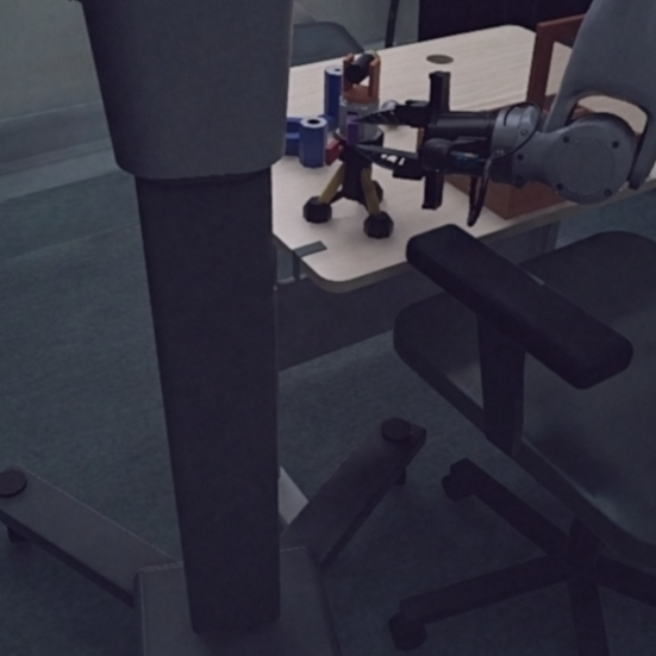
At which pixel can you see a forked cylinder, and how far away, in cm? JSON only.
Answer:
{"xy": [361, 68], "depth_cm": 94.4}

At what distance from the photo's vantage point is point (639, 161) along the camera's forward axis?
31.87 inches

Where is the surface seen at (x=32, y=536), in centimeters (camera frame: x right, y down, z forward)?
(-47.2, 33.3, 138.0)

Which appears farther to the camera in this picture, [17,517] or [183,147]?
[17,517]

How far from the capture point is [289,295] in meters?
1.404

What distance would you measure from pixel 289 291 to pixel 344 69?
0.498m

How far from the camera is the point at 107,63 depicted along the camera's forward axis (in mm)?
674

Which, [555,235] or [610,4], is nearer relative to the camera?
[610,4]

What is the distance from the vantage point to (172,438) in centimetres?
92.1

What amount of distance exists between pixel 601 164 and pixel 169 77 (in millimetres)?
400

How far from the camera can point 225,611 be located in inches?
43.88

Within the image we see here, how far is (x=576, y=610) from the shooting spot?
129.2 cm

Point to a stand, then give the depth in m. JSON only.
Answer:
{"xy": [312, 212], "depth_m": 1.054}

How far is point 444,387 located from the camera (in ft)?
3.541

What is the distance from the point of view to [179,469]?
948mm

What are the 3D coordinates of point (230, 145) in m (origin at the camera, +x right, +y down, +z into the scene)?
(-0.082, -0.152, 0.722)

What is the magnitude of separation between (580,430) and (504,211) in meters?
0.284

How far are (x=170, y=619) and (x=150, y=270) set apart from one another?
2.074 feet

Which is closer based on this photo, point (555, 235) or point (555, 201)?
point (555, 201)

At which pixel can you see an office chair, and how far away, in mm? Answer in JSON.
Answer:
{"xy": [561, 391], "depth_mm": 1051}
